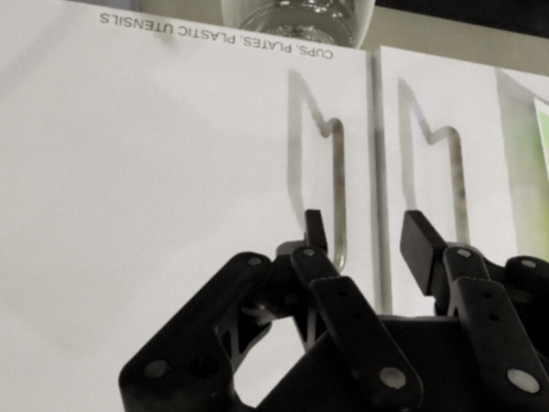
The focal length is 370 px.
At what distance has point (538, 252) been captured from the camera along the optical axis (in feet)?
0.906

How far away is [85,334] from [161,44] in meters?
0.196

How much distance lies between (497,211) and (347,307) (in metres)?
0.242

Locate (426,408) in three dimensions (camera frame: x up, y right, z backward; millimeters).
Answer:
(-40, 30, -72)

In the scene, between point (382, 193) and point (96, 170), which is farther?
point (382, 193)

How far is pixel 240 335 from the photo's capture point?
12.0cm

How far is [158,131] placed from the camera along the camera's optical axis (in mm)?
249

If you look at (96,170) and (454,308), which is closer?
(454,308)

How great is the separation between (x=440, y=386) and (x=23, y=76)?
0.922ft

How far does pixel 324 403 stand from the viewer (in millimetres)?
73

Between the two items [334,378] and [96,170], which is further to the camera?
[96,170]

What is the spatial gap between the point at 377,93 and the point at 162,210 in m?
0.185

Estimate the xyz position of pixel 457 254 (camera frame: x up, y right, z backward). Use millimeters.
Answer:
(-16, 62, -121)

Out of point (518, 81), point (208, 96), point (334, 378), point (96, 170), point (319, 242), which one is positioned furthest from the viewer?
point (518, 81)

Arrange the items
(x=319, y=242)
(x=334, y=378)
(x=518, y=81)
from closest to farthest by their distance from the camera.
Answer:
1. (x=334, y=378)
2. (x=319, y=242)
3. (x=518, y=81)

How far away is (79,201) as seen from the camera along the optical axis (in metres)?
0.229

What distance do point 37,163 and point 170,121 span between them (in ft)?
0.272

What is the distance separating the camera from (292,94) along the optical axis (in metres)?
0.275

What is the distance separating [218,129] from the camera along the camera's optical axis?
0.844 ft

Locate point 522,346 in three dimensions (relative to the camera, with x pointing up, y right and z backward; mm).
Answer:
(-31, 54, -78)

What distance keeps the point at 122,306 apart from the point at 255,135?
14.0 cm

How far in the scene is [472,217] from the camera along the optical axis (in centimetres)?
27.1

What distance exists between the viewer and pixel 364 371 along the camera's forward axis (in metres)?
0.072
